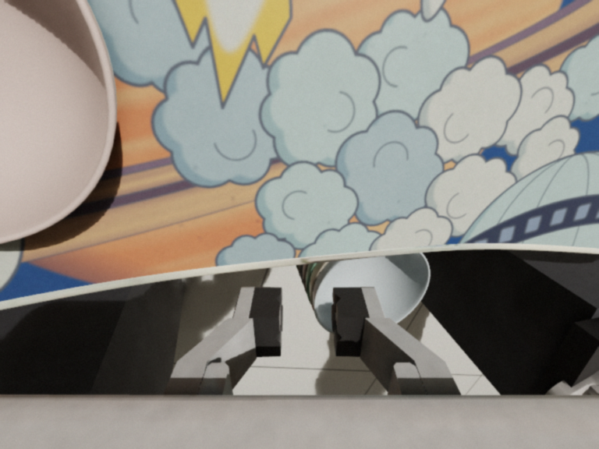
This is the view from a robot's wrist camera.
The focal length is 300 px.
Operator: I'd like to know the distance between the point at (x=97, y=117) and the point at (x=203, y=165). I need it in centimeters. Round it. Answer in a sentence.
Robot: The distance of the point at (x=97, y=117) from the point at (x=203, y=165) is about 3cm.
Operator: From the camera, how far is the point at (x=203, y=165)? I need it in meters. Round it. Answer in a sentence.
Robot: Relative to the camera, the point at (x=203, y=165) sits at a depth of 0.10m.
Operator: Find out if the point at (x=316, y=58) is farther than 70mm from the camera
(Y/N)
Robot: Y.
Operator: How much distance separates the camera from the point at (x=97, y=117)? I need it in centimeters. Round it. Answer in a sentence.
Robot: In this image, the depth of the point at (x=97, y=117) is roughly 8cm.
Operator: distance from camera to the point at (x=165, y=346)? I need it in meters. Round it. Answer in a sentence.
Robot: The point at (x=165, y=346) has a depth from the camera of 0.31m.
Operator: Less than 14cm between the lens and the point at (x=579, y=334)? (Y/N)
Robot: N.
